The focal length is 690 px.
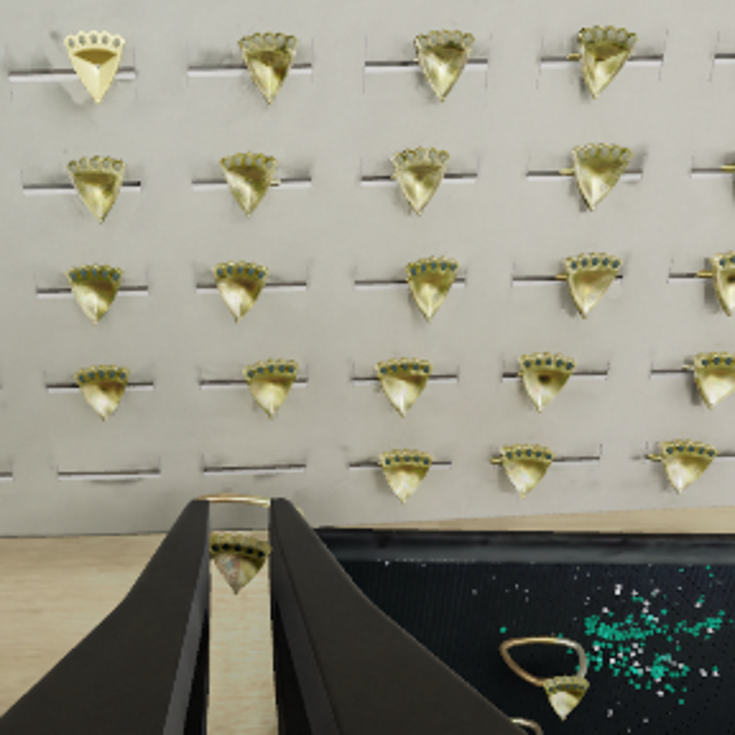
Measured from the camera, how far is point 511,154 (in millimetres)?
117

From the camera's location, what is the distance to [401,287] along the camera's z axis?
0.124 meters

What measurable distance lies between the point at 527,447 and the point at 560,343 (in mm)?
21

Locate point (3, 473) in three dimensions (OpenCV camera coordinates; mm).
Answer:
(-70, 20, 124)

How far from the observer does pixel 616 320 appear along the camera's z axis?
0.443ft

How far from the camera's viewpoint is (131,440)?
4.97 inches

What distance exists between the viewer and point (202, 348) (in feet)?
0.397

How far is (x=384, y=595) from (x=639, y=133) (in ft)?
0.357

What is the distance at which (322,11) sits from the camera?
10.1 cm

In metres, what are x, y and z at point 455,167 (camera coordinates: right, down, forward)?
(0.014, -0.034, 0.116)

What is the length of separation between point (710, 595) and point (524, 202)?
0.362 feet

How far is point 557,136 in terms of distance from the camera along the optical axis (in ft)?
0.385

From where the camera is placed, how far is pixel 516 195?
0.395 feet
